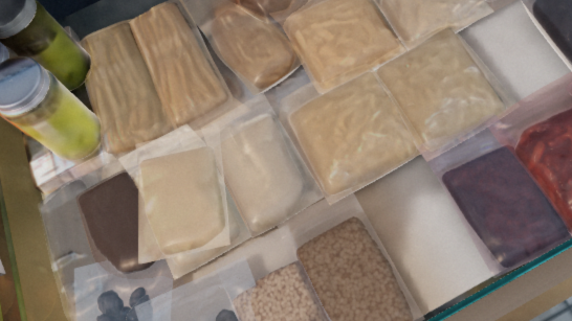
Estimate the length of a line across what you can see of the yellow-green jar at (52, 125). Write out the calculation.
True span ≈ 5.9 cm
Edge pixels: (38, 141), (77, 99)
Span in pixels = sqrt((77 - 38)^2 + (141 - 99)^2) = 57 px
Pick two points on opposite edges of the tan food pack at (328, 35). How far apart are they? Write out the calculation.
True span ≈ 11.0 cm
Edge pixels: (299, 54), (377, 5)
Span in pixels = sqrt((377 - 299)^2 + (54 - 5)^2) = 92 px
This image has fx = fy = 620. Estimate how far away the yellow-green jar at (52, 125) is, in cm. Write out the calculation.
Distance from the camera = focal length * true span / span in pixels = 620 * 5.9 / 57 = 64.2 cm
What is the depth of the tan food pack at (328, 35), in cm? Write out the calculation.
Distance from the camera = focal length * true span / span in pixels = 620 * 11.0 / 92 = 74.1 cm
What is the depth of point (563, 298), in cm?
117.0
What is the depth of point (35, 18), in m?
0.668
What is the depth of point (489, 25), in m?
0.734
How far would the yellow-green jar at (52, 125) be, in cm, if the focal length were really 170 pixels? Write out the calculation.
Distance from the camera = focal length * true span / span in pixels = 170 * 5.9 / 57 = 17.6 cm
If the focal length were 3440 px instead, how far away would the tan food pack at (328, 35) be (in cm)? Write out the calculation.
Distance from the camera = focal length * true span / span in pixels = 3440 * 11.0 / 92 = 411.3 cm
